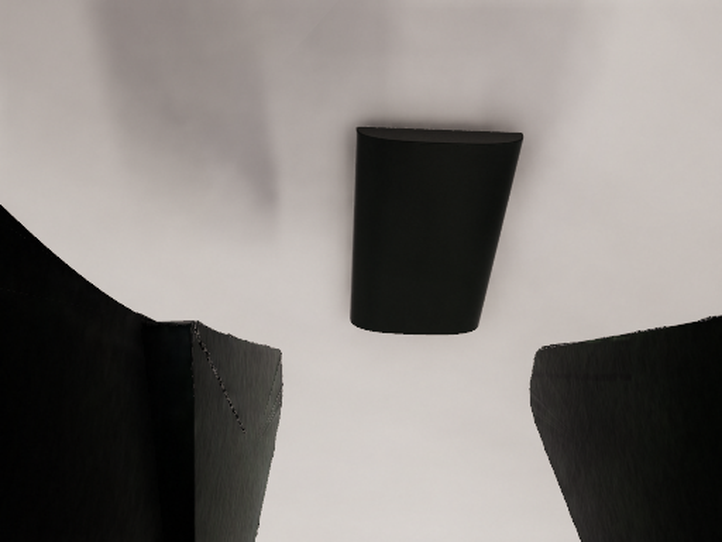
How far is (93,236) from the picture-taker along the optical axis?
0.155 metres

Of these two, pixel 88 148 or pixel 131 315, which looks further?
pixel 88 148

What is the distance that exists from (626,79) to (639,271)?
0.197 ft

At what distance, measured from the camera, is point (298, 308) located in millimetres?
172

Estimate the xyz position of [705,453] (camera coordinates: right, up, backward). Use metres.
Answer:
(0.035, -0.018, -0.056)

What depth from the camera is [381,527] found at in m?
0.261

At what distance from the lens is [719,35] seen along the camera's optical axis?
0.120 m

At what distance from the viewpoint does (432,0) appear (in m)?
0.116

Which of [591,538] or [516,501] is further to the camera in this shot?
[516,501]

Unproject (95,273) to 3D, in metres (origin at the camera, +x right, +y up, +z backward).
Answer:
(-0.078, -0.001, -0.163)

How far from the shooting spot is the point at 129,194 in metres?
0.146

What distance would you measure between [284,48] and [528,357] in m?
0.124

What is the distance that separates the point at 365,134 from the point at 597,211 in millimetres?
67

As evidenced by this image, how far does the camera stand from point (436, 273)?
0.152 m

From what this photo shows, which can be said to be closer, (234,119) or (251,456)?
(251,456)

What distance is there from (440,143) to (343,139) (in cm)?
2.4

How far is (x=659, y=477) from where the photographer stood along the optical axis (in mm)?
65
